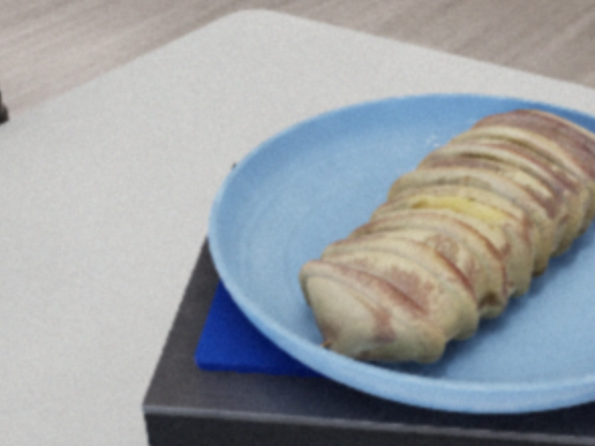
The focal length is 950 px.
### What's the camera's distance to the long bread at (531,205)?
13.3 in

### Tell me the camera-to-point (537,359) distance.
12.7 in

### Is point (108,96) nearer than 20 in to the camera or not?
no

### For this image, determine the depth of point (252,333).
13.7 in

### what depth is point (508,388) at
11.0 in

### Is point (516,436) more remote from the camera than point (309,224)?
no

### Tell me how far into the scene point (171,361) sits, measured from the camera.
13.5 in

